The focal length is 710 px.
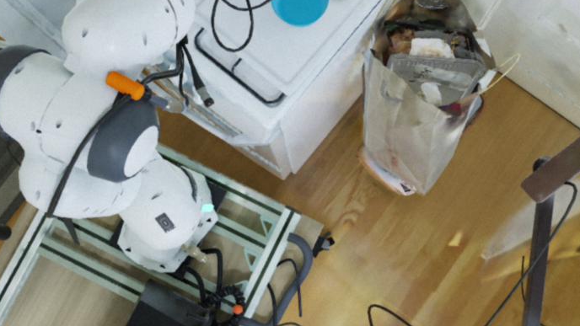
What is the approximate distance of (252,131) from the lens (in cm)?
156.2

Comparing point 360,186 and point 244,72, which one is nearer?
point 244,72

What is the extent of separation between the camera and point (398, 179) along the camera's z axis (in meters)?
1.798

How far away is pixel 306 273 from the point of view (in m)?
1.472

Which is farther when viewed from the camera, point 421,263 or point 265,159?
point 421,263

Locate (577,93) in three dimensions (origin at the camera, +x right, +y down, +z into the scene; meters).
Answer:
(0.897, -0.218, 2.152)

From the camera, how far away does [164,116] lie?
2451 millimetres

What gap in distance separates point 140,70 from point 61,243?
77.0 centimetres

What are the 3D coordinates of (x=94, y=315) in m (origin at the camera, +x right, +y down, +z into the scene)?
(-0.409, 0.320, 1.522)

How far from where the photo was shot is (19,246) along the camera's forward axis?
151.3cm

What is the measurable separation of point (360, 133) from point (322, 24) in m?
0.971

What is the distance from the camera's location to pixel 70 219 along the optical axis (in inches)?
50.89

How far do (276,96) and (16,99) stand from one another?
29.82 inches

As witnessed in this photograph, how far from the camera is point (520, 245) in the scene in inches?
91.64

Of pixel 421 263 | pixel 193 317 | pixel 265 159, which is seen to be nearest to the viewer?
pixel 193 317

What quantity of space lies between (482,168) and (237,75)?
1163 mm

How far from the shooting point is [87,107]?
2.633ft

